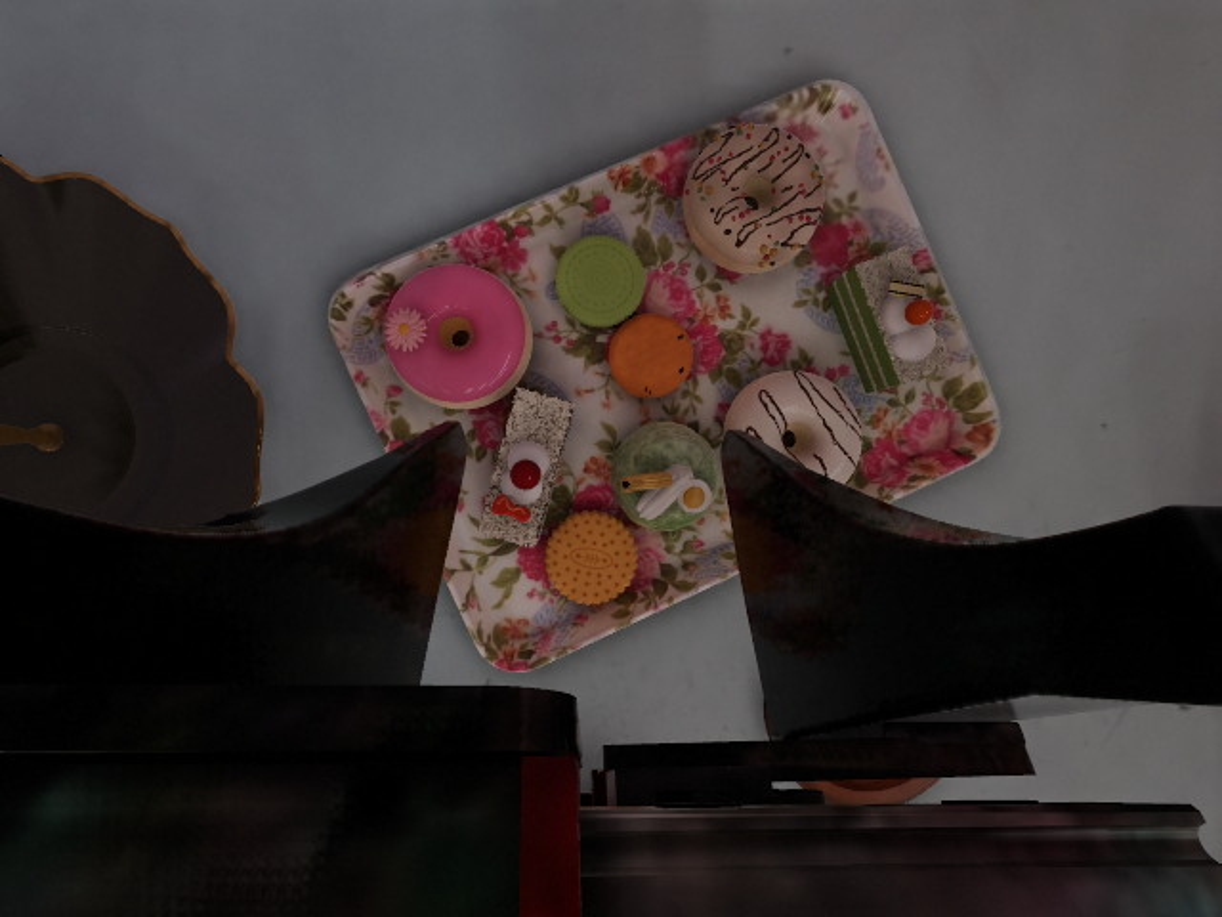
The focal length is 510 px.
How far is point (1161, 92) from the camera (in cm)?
29.6
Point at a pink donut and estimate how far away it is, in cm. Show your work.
Pixel: (491, 319)
Edges: (405, 283), (511, 389)
Size in the image = sqrt((511 - 405)^2 + (389 - 283)^2) = 150 px
Physical size: about 7.0 cm
Depth = focal length * physical size / size in the image = 510 * 7.0 / 150 = 23.8 cm
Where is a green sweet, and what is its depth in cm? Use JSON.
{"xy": [659, 472], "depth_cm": 23.4}
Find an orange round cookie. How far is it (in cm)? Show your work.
Pixel: (581, 568)
Edges: (544, 557), (637, 557)
Size in the image = 637 - 544 = 93 px
Physical size: about 4.8 cm
Depth = focal length * physical size / size in the image = 510 * 4.8 / 93 = 26.3 cm
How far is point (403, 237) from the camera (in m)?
0.272
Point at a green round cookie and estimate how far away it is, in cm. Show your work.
Pixel: (587, 270)
Edges: (599, 235), (599, 326)
Size in the image = 326 - 235 = 91 px
Physical size: about 4.7 cm
Depth = focal length * physical size / size in the image = 510 * 4.7 / 91 = 26.3 cm
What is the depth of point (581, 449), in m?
0.273
